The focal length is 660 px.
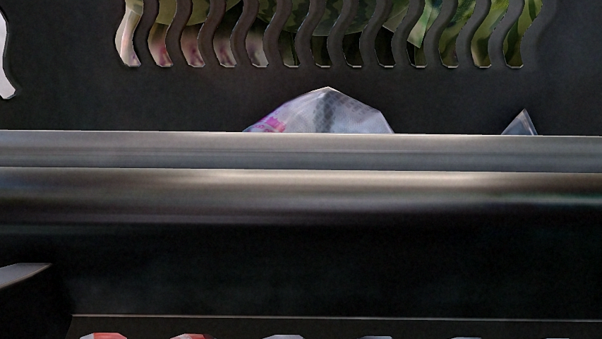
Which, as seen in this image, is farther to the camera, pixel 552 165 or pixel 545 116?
pixel 545 116

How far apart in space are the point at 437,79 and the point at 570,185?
0.360m

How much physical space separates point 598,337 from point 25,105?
0.363m

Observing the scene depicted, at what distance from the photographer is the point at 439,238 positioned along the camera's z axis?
95 mm

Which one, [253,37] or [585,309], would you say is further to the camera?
[253,37]

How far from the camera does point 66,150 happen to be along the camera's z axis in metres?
0.110

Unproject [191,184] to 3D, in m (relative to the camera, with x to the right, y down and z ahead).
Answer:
(-0.017, 0.002, 0.101)

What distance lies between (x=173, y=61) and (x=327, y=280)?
0.368 meters

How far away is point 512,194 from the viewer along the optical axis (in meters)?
0.100

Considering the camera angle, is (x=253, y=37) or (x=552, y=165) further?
(x=253, y=37)

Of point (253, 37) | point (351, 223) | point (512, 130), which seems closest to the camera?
point (351, 223)

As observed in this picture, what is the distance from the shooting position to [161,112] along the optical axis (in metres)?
0.461

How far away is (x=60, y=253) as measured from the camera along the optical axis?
0.096m

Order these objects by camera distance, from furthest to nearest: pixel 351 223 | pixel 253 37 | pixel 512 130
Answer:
pixel 253 37 > pixel 512 130 > pixel 351 223

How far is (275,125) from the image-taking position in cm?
42.1

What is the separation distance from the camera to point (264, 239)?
95mm

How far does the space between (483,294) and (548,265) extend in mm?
10

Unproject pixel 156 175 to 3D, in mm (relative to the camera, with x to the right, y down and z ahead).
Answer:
(-22, 1, 103)

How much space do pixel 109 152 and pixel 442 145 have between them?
0.056m

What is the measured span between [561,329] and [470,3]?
0.519 m

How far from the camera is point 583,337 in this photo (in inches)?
6.40

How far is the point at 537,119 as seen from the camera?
46.7cm

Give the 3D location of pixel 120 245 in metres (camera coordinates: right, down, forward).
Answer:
(-0.026, 0.011, 0.095)
